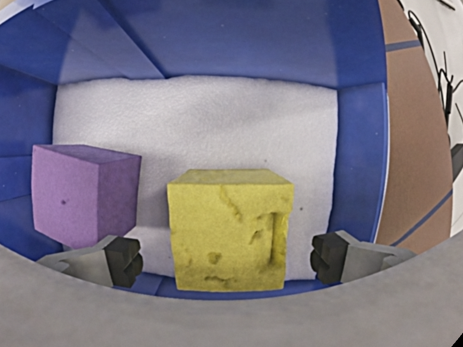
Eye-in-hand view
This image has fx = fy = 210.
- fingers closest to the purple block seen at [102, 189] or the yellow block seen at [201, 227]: the yellow block
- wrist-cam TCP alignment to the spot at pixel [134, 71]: left by 65 millimetres; up by 102 millimetres
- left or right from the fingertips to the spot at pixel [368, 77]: right
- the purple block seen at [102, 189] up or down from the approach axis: up
